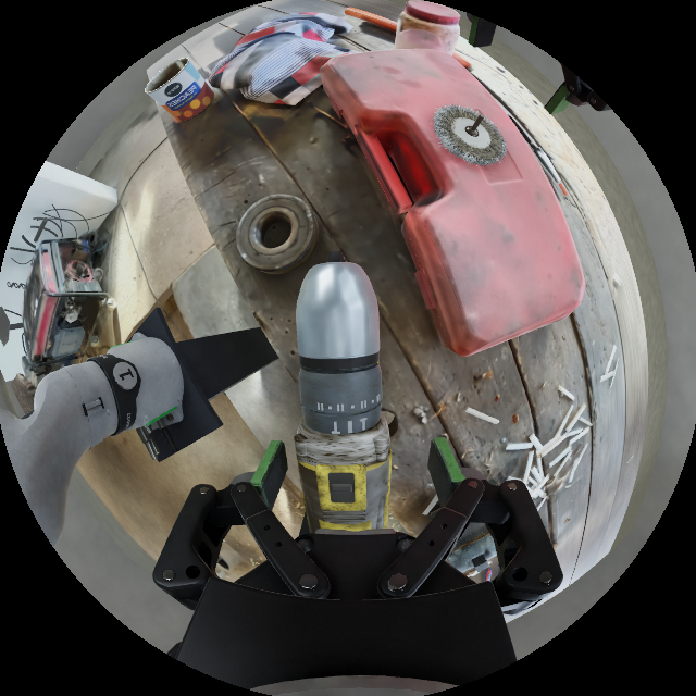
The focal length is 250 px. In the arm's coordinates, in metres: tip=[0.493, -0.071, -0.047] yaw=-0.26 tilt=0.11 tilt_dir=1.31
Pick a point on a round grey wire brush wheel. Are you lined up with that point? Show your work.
Round grey wire brush wheel: pixel (465, 143)
Spot straight below the gripper: (357, 435)
Error right in the picture ~ 0.136 m
Error up in the picture ~ 0.282 m
Picture right, in the arm's axes = (cos(yaw), sin(yaw)) = (cos(-0.26), sin(-0.26)) = (0.966, -0.257)
Picture up, in the arm's axes = (-sin(yaw), cos(yaw)) = (0.257, 0.966)
Move = error right * picture right + error up * picture up = 0.136 * (0.966, -0.257) + 0.282 * (0.257, 0.966) = (0.204, 0.237) m
New position = tip + move = (0.493, -0.071) + (0.204, 0.237) = (0.697, 0.166) m
Length of the move = sqrt(0.204**2 + 0.237**2) = 0.313 m
Lined up (within 0.02 m)? 0.313 >= 0.02, so no
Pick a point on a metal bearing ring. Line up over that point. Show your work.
Metal bearing ring: pixel (272, 257)
Spot straight below the gripper: (357, 435)
Error right in the picture ~ -0.105 m
Error up in the picture ~ 0.160 m
Picture right, in the arm's axes = (cos(yaw), sin(yaw)) = (cos(-0.26), sin(-0.26)) = (0.966, -0.257)
Picture up, in the arm's axes = (-sin(yaw), cos(yaw)) = (0.257, 0.966)
Move = error right * picture right + error up * picture up = -0.105 * (0.966, -0.257) + 0.160 * (0.257, 0.966) = (-0.060, 0.182) m
New position = tip + move = (0.493, -0.071) + (-0.060, 0.182) = (0.433, 0.111) m
Length of the move = sqrt((-0.060)**2 + 0.182**2) = 0.192 m
Lined up before the move (within 0.02 m)? 0.192 >= 0.02, so no
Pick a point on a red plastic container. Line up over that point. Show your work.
Red plastic container: pixel (502, 233)
Spot straight below the gripper: (357, 435)
Error right in the picture ~ 0.169 m
Error up in the picture ~ 0.171 m
Picture right, in the arm's axes = (cos(yaw), sin(yaw)) = (cos(-0.26), sin(-0.26)) = (0.966, -0.257)
Picture up, in the arm's axes = (-sin(yaw), cos(yaw)) = (0.257, 0.966)
Move = error right * picture right + error up * picture up = 0.169 * (0.966, -0.257) + 0.171 * (0.257, 0.966) = (0.207, 0.122) m
New position = tip + move = (0.493, -0.071) + (0.207, 0.122) = (0.700, 0.051) m
Length of the move = sqrt(0.207**2 + 0.122**2) = 0.240 m
Lined up before the move (within 0.02 m)? 0.240 >= 0.02, so no
